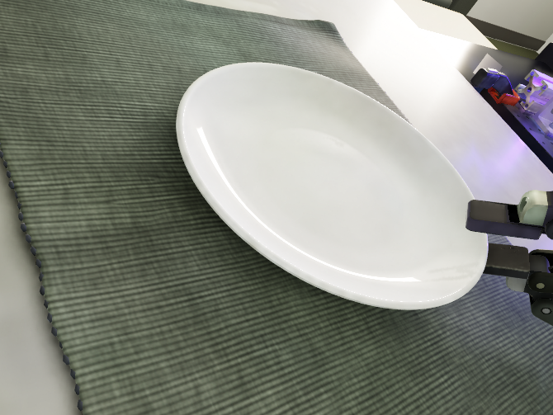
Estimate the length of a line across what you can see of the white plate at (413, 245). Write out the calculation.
True size ≈ 19.1 cm
Edge pixels: (187, 89), (477, 282)
Size in pixels = √((477 − 187)² + (282 − 89)²) = 348 px
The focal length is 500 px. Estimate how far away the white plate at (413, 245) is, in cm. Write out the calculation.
Depth = focal length × true size ÷ size in pixels = 500 × 19.1 ÷ 348 = 27.4 cm
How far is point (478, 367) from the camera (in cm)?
27.9
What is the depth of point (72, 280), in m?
0.197
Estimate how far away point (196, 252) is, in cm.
23.4
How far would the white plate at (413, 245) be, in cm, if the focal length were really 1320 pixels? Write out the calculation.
Depth = focal length × true size ÷ size in pixels = 1320 × 19.1 ÷ 348 = 72.4 cm
